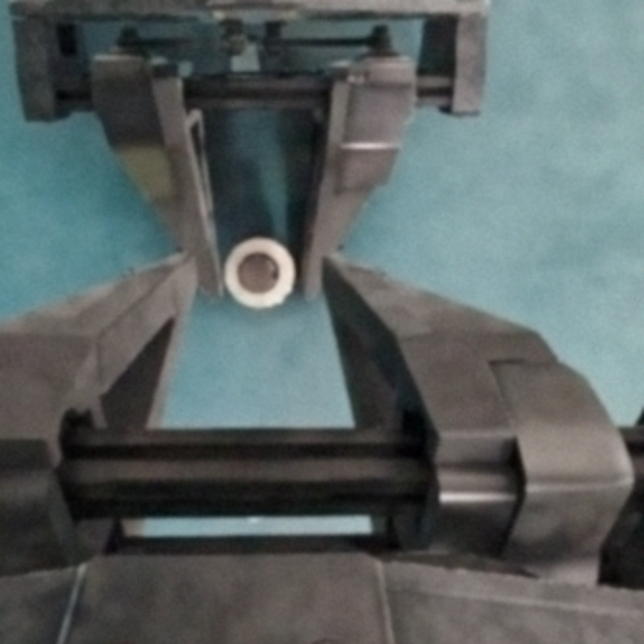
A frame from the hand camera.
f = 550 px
camera-to-pixel column 76, row 33 distance: 18.1 cm
pixel column 380, row 387 camera distance: 13.6 cm
nearest to cam (pixel column 91, row 298|pixel column 12, row 227): pixel column 91, row 298
farther target (pixel column 480, row 122, pixel column 376, row 422): pixel column 480, row 122
pixel column 28, row 279 distance to camera: 22.6 cm
